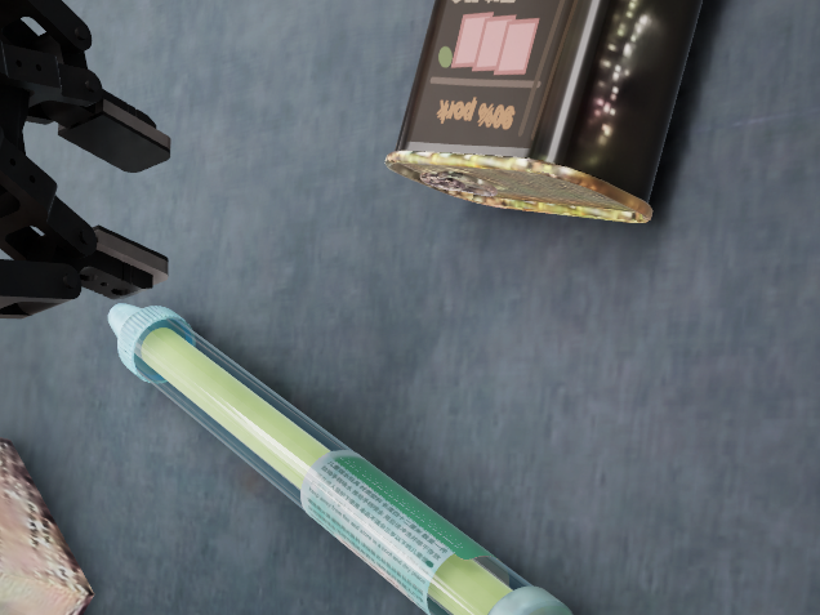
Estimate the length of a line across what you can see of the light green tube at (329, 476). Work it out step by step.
Physical span ≈ 2.7 cm
Endpoints: (305, 510), (350, 449)
Apparent span = √((350 - 305)² + (510 - 449)²) = 76 px
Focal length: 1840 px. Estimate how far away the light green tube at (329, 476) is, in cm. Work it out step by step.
Depth = focal length · physical span / apparent span = 1840 · 2.7 / 76 = 65.4 cm
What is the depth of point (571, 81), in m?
0.578
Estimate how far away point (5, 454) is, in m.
0.870
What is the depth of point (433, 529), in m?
0.609
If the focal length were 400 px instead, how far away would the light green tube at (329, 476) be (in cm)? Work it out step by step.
Depth = focal length · physical span / apparent span = 400 · 2.7 / 76 = 14.2 cm
